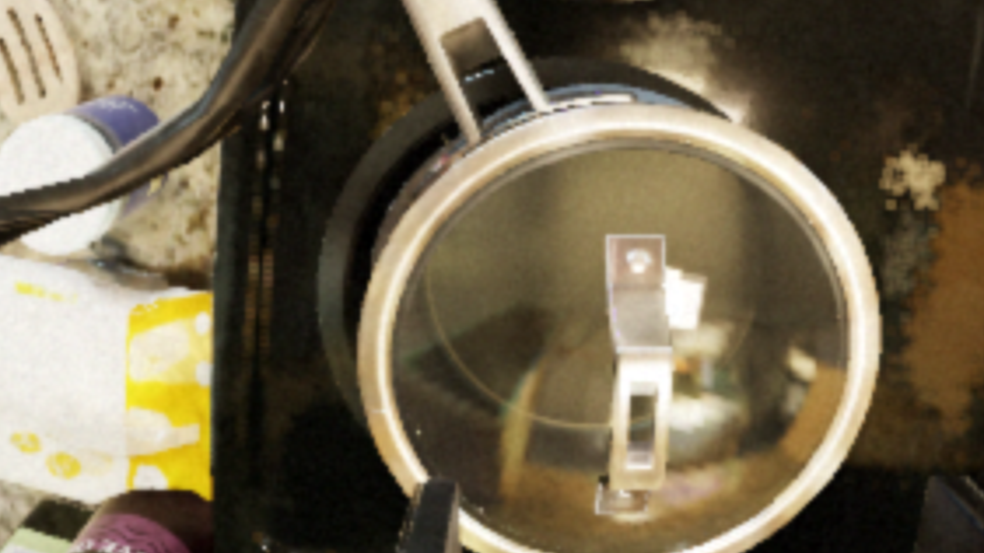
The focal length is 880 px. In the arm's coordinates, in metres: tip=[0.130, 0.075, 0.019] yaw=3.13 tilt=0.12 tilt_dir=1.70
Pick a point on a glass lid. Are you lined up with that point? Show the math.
Glass lid: pixel (695, 414)
Spot straight below the gripper: (634, 329)
Gap right in the picture: about 0.024 m
Gap up in the picture: about -0.037 m
Picture right, in the arm's axes = (cos(yaw), sin(yaw)) = (cos(3.13), sin(3.13)) = (-1.000, 0.012)
Picture up, in the arm's axes = (-sin(yaw), cos(yaw)) = (-0.012, -1.000)
Move = gap right * picture right + gap up * picture up = 0.024 * (-1.000, 0.012) + (-0.037) * (-0.012, -1.000) = (-0.024, 0.037) m
Goal = tip + move = (0.130, 0.075) + (-0.024, 0.037) = (0.106, 0.112) m
Length of the move = sqrt((-0.024)^2 + 0.037^2) = 0.044 m
Lined up (within 0.02 m)? 0.044 >= 0.02, so no
